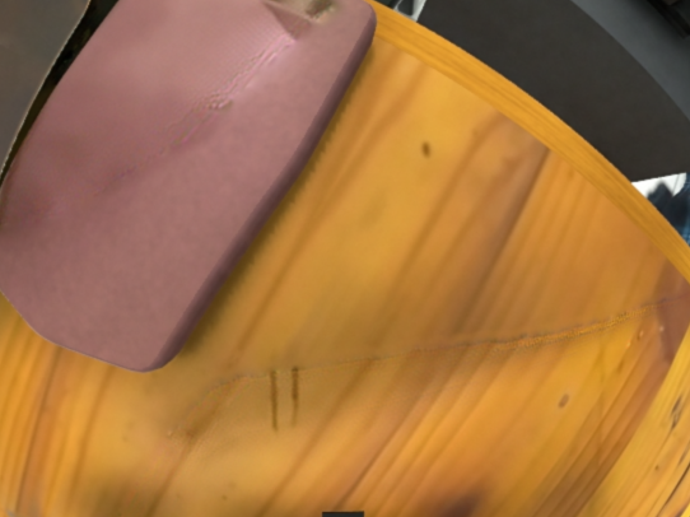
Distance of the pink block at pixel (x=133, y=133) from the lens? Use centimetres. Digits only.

7.8

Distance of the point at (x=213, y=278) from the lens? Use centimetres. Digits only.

7.9

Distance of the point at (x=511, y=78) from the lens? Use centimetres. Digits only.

17.5

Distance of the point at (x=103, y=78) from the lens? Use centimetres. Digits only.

7.8

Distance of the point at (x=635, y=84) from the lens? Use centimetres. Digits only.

12.1

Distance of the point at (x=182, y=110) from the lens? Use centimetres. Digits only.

8.0

